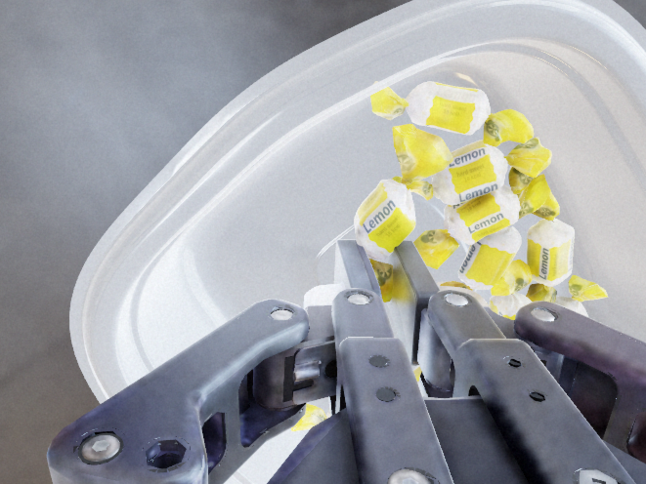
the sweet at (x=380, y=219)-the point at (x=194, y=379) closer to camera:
point at (x=194, y=379)
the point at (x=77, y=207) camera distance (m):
0.181
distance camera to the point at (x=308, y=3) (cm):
16.3
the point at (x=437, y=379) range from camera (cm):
13.0
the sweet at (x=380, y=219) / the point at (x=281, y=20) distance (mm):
68
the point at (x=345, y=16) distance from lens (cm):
16.5
